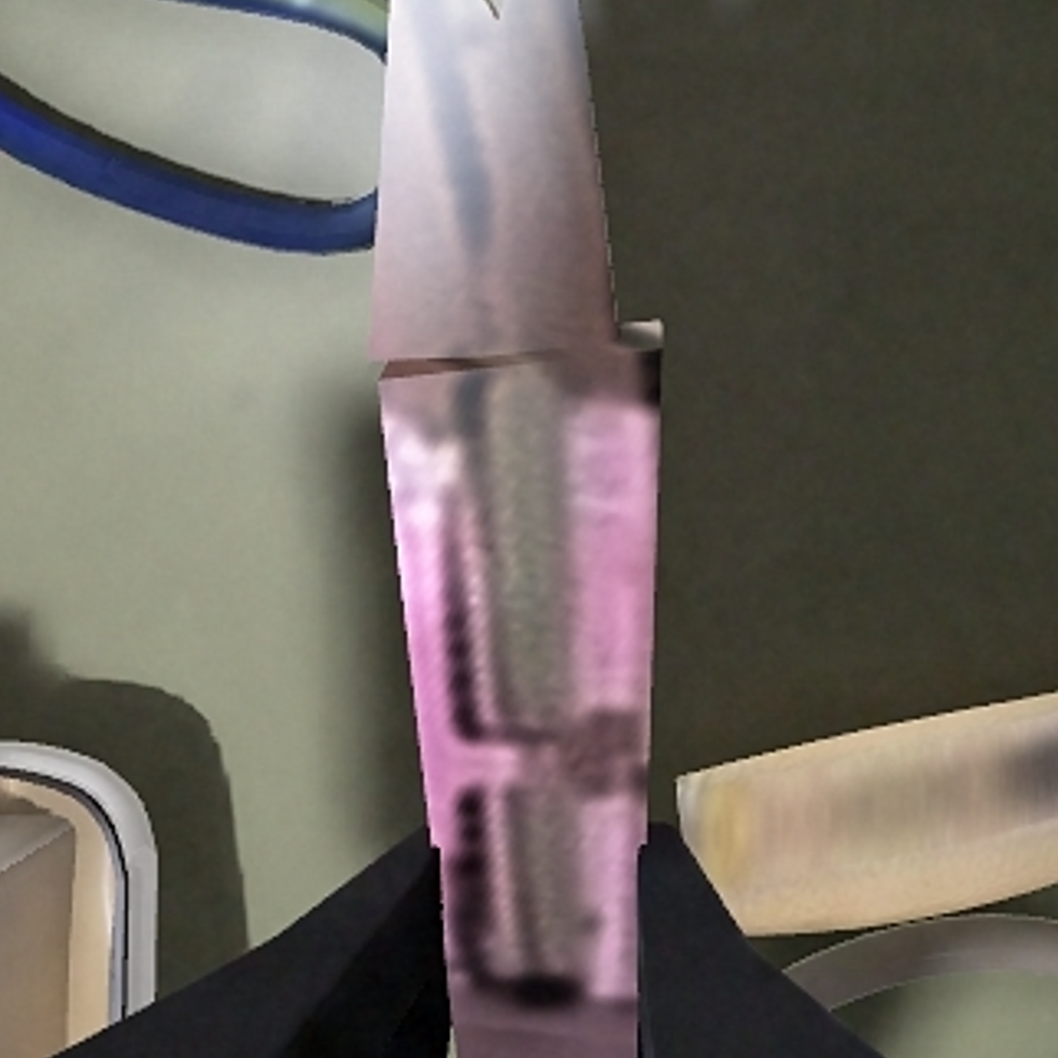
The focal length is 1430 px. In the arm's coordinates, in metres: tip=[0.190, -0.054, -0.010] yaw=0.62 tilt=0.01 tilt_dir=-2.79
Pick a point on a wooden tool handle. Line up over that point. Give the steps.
Wooden tool handle: pixel (839, 796)
Going straight down, the gripper lands at: (593, 584)
Gap right in the picture ≈ 0.033 m
Gap up in the picture ≈ -0.020 m
Picture right, in the arm's axes = (cos(yaw), sin(yaw)) = (cos(0.62), sin(0.62)) = (0.814, 0.581)
Picture up, in the arm's axes = (-sin(yaw), cos(yaw)) = (-0.581, 0.814)
Move = gap right * picture right + gap up * picture up = 0.033 * (0.814, 0.581) + (-0.020) * (-0.581, 0.814) = (0.038, 0.003) m
New position = tip + move = (0.190, -0.054) + (0.038, 0.003) = (0.228, -0.051) m
Length of the move = sqrt(0.038^2 + 0.003^2) = 0.038 m
Lined up before the move (within 0.02 m)? 0.038 >= 0.02, so no
